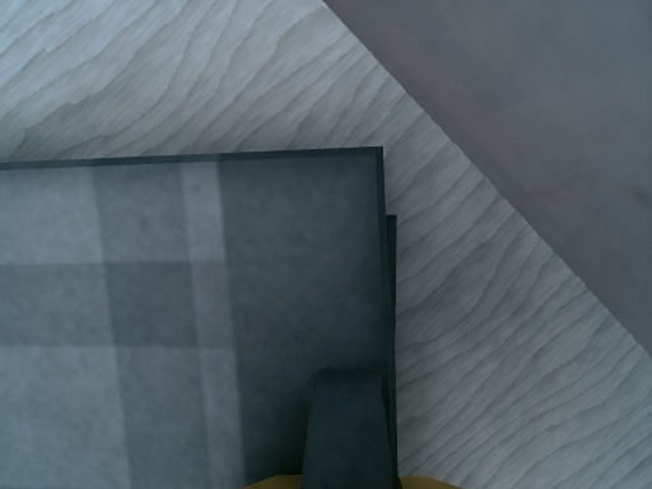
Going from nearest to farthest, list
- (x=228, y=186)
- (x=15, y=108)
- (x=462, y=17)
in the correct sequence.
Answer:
(x=228, y=186), (x=15, y=108), (x=462, y=17)

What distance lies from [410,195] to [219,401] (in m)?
0.06

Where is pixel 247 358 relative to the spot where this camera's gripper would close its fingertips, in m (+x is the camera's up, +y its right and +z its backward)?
(0.024, -0.016, 0.005)

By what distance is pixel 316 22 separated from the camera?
10.9 cm

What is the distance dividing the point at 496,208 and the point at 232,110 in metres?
0.06

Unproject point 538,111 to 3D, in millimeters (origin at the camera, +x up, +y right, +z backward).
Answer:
(54, 86, -213)

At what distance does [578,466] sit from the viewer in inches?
4.91

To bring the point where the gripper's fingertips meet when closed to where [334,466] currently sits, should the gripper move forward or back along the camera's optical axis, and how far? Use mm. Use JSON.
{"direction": "back", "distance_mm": 18}

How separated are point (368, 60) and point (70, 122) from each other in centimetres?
6.4

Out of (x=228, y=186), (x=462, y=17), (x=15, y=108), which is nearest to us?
(x=228, y=186)

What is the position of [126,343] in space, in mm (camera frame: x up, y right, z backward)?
(-16, -32, -84)

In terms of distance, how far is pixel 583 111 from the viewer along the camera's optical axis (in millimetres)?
214

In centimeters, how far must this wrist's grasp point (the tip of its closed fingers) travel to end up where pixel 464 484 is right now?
4.9

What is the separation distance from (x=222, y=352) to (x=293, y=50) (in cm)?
6.4

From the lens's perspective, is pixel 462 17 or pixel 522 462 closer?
pixel 522 462

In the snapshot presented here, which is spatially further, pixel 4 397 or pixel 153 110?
pixel 153 110

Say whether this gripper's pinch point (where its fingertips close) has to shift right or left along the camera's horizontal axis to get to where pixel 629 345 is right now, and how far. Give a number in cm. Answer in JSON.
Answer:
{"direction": "right", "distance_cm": 6.6}

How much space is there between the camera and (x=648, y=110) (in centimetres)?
21.5

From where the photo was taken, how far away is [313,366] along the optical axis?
8.1 centimetres

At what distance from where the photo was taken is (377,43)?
0.21m

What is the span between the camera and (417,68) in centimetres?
20.8

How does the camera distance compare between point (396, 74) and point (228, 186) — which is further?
point (396, 74)

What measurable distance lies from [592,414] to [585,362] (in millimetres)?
13

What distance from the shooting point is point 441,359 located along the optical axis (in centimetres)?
12.0

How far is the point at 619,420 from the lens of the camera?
12.4 centimetres

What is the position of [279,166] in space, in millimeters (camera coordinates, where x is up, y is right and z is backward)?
(12, -7, -77)

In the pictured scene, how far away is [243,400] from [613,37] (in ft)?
0.69
